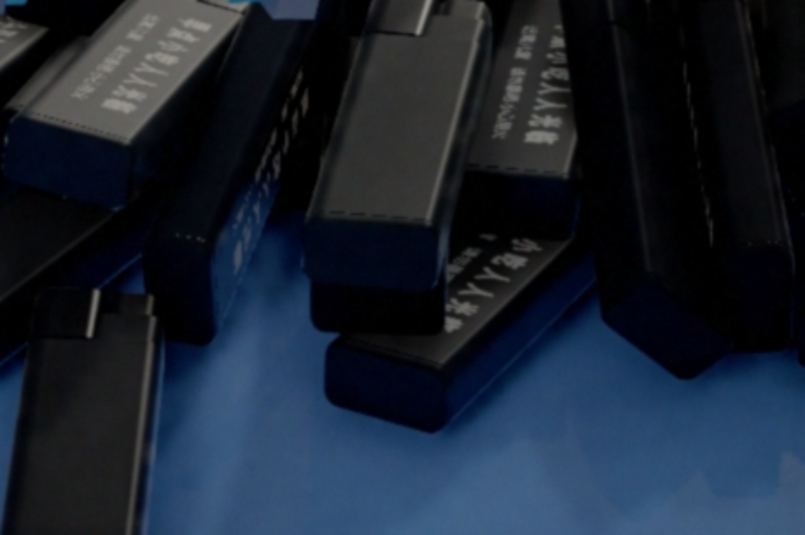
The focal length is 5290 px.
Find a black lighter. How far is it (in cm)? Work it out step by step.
Position in the image: (67, 389)
Edge pixels: (17, 408), (159, 423)
Span in pixels = √((159 − 17)² + (423 − 408)²) = 143 px
Physical span ≈ 2.1 cm
Depth = focal length × physical span / span in pixels = 5290 × 2.1 / 143 = 77.7 cm
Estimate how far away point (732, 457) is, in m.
0.777
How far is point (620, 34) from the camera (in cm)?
82.7
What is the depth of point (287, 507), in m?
0.764
